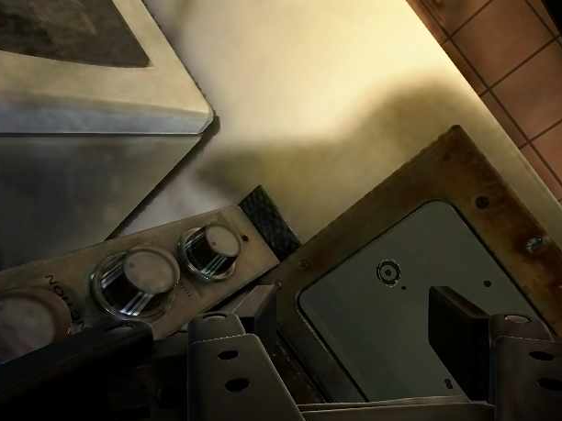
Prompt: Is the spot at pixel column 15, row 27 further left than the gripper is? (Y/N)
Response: Y.

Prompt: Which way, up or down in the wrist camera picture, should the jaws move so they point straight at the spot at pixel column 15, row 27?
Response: Up.

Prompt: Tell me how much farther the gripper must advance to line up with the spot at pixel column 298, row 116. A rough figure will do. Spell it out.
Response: Seventeen centimetres.

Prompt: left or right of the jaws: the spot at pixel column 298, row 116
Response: Left.

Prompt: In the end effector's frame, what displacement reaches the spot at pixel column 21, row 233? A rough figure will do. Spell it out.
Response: Left: twenty-six centimetres, then up: two centimetres, then forward: fifteen centimetres.

